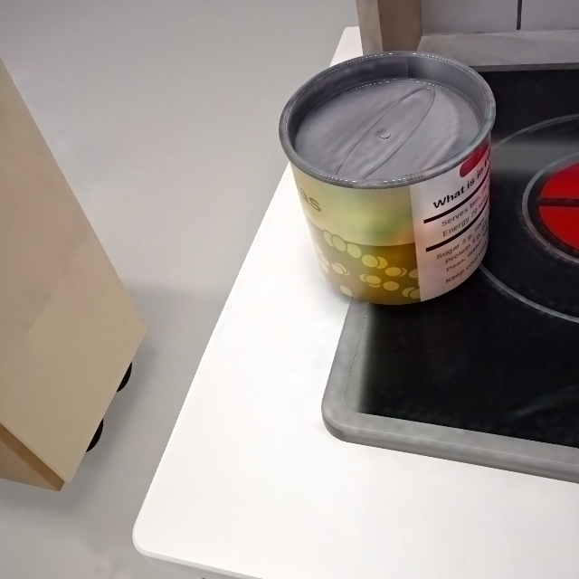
Camera-to-spot at pixel column 436, row 225 range?
a. 19cm b. 13cm c. 29cm
=> a
how far between the spot at pixel column 328, row 479 and the can at pixel column 354, row 247
a. 5cm b. 7cm
=> b
the depth at the can at pixel column 354, row 247?
a. 6cm b. 14cm c. 20cm d. 9cm
=> c
Camera distance of the spot at pixel column 229, row 450?
a. 21cm b. 65cm c. 37cm
=> a
Tell me the distance from the viewpoint to the spot at pixel column 199, row 487.
a. 6cm b. 11cm c. 3cm d. 20cm
=> d
What is the depth value of the spot at pixel column 485, row 497?
a. 6cm b. 18cm c. 10cm
=> b
